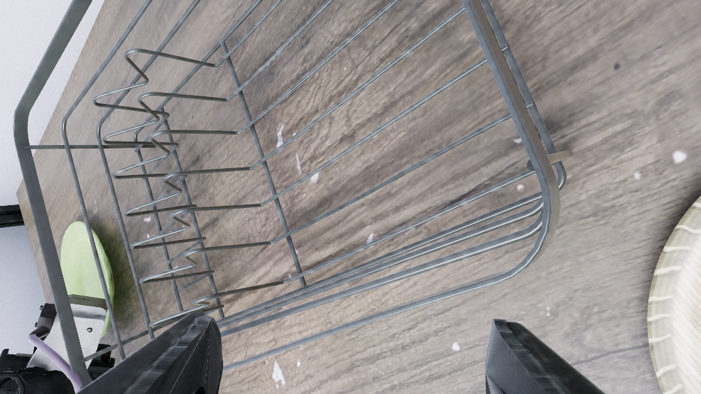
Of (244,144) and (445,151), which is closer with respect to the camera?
(445,151)

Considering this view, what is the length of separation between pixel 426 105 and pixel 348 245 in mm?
112

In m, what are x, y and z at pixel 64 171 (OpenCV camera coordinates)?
(-0.399, -0.036, 0.646)

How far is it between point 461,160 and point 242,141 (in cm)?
20.1

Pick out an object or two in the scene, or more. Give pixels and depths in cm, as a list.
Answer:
- grey wire dish rack [528,136]: 12.9 cm

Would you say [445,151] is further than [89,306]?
No

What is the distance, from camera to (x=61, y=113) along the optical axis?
2.084 feet

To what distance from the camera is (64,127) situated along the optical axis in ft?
1.410

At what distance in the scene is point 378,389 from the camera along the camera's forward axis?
0.322m

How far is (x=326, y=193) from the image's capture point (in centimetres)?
33.6

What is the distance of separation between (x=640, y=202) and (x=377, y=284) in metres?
0.126

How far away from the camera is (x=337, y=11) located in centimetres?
31.3

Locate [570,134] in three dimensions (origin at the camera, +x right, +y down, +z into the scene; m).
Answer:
(0.108, -0.031, 0.228)

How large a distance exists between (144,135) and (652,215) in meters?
0.464

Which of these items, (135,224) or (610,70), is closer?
(610,70)

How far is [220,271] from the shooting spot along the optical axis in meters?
0.430

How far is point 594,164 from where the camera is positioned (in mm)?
222

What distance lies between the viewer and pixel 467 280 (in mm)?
271
